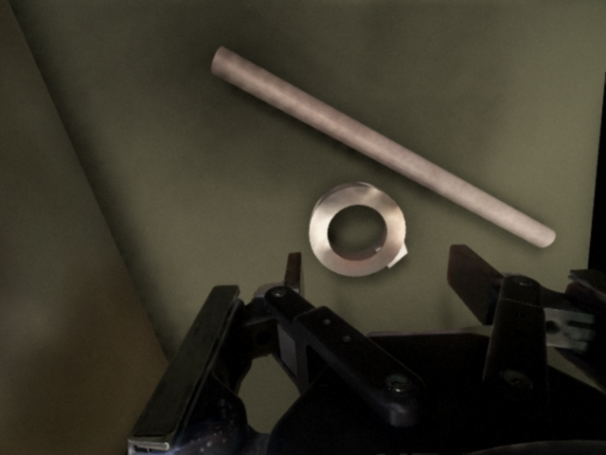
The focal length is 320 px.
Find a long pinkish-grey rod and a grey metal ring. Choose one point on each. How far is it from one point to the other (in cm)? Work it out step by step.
Long pinkish-grey rod: at (395, 153), depth ≈ 19.8 cm
Grey metal ring: at (387, 253), depth ≈ 22.0 cm
Difference in the image plane ≈ 6.5 cm
Depth difference = 22.0 - 19.8 = 2.2 cm
Straight-line distance = √(difference in the image plane² + depth difference²) = √(6.5² + 2.2²) = 6.9 cm
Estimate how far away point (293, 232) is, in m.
0.24
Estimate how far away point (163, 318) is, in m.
0.27
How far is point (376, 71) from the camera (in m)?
0.20
